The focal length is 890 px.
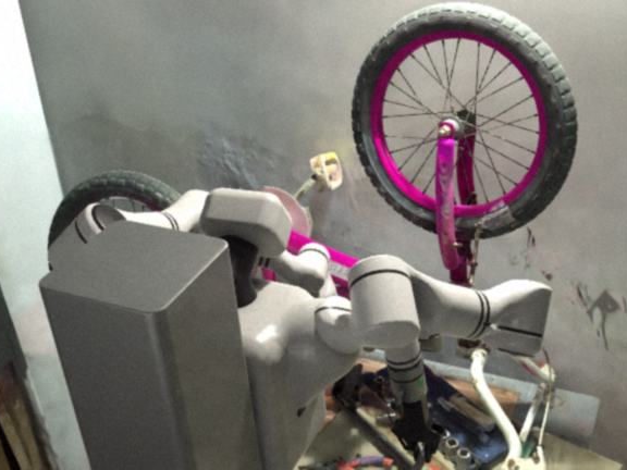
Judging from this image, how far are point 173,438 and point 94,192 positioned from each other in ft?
2.986

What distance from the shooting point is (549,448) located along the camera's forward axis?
167.1cm

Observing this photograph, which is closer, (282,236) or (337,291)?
(282,236)

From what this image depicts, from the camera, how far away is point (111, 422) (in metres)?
1.089

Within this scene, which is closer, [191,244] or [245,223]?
[191,244]

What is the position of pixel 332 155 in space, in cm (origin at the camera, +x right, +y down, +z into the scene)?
(3.9, -16.4, 183.3)

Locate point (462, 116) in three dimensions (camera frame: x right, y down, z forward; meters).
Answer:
(0.260, -0.207, 1.556)

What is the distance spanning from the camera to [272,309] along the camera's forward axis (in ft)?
4.060

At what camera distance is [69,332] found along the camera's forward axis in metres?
1.035

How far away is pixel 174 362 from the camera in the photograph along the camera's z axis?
1001 mm

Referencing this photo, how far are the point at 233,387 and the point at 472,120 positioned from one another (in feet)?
2.273

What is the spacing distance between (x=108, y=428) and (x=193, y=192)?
0.540m

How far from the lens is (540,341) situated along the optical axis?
4.160 ft

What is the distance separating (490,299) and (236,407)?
0.374 meters

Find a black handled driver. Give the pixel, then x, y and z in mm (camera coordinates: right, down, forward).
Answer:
(480, 431), at (318, 374, 1690)

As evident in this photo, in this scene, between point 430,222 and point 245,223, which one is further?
point 430,222

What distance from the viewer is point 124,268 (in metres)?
1.037

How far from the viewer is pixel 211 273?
3.408 ft
